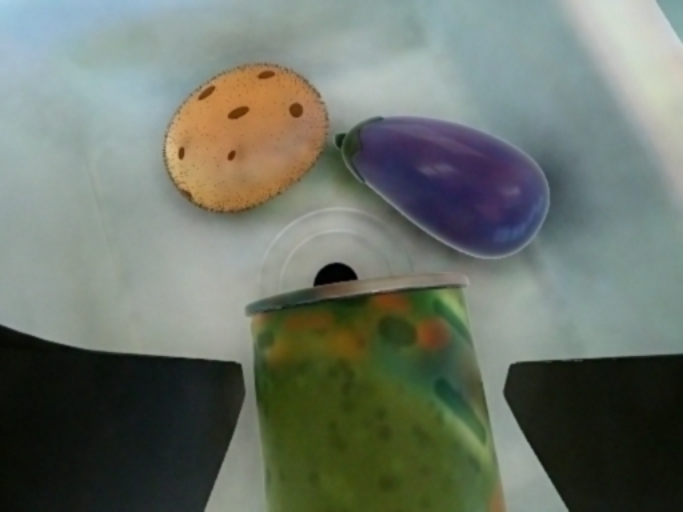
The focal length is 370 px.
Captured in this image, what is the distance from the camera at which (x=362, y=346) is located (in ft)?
0.257

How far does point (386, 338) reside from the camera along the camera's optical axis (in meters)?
0.079

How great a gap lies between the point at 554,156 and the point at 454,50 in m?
0.065

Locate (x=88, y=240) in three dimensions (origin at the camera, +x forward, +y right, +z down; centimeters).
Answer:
(13.2, -9.0, -0.5)

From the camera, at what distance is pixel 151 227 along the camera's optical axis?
0.147m

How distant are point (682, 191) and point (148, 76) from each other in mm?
172

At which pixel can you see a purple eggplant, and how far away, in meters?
(472,172), 0.111 meters

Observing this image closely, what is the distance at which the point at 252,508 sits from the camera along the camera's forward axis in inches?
5.07

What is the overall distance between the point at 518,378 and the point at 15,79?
174 millimetres

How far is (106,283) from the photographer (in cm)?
13.3

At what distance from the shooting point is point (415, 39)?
16.3 centimetres

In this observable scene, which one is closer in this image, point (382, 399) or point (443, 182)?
point (382, 399)

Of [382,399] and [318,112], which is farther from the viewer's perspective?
[318,112]

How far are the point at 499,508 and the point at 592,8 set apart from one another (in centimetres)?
13.0

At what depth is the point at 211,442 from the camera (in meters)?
0.081

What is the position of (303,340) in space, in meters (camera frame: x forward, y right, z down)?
(0.082, -0.008, 0.019)

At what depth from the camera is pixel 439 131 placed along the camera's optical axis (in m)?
0.118

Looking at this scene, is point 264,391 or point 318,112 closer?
point 264,391

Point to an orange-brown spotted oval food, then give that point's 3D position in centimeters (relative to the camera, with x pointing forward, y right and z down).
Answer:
(218,154), at (11.9, -4.0, -3.3)
